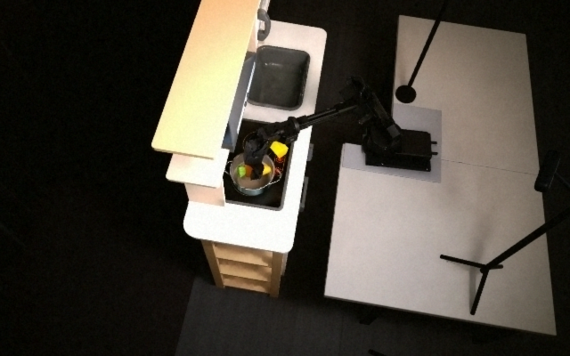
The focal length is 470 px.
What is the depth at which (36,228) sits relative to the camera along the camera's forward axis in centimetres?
179.0

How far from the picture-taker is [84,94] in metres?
2.085

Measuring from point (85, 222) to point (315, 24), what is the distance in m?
1.423

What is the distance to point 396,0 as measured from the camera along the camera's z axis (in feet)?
8.059

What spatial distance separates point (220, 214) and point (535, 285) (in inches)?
35.89

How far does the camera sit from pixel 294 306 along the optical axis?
1.704m

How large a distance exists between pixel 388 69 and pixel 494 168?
2.260 feet

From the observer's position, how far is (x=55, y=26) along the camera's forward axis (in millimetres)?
1812

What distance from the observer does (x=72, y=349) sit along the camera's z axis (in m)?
1.598

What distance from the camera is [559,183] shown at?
6.530 feet

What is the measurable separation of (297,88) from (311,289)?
73.4cm

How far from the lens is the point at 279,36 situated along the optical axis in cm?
156.2

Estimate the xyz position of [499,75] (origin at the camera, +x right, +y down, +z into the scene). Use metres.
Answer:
(0.769, -0.369, 1.689)

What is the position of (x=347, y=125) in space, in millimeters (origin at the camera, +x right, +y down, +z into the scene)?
(278, -234, 2080)

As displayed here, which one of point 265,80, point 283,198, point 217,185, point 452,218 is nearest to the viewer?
point 217,185

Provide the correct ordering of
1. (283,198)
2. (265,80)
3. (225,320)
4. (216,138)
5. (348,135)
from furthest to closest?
1. (348,135)
2. (225,320)
3. (265,80)
4. (283,198)
5. (216,138)

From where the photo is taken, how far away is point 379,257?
1.353 meters

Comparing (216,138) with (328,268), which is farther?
(328,268)

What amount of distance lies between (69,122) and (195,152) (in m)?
1.376

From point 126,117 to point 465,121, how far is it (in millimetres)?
1373

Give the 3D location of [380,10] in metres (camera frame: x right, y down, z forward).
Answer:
(0.492, -0.863, 2.418)

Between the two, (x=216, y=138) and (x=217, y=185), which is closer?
(x=216, y=138)

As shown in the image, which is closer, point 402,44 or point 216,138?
point 216,138
